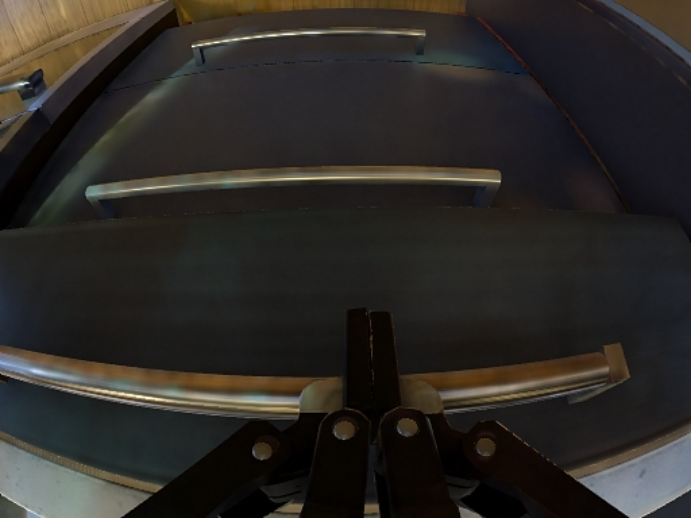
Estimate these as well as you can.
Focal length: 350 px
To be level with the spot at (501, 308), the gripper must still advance 4 centimeters.
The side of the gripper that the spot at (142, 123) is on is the left.
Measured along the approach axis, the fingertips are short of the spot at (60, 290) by 5 centimeters.
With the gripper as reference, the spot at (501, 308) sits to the right.
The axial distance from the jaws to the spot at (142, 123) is 30 centimeters.
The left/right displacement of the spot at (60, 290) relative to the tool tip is 19 centimeters left.
